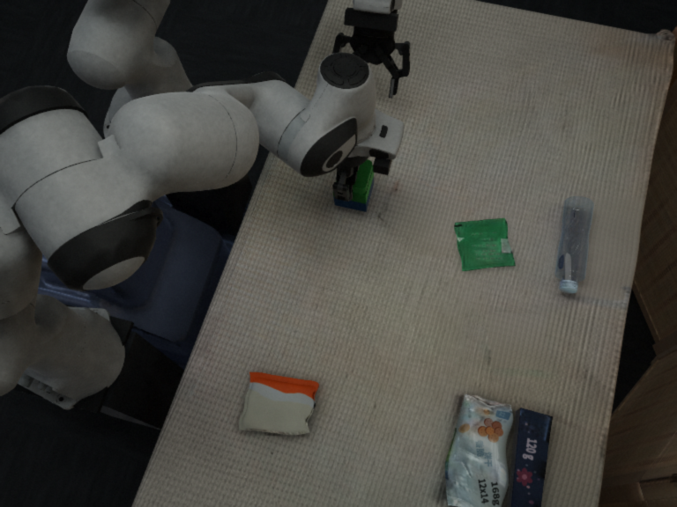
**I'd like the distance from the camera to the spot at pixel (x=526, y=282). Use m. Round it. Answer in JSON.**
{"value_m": 1.3}

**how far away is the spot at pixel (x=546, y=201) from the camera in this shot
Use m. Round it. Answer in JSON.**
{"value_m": 1.3}

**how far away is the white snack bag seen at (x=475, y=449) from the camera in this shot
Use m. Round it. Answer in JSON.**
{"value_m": 1.1}

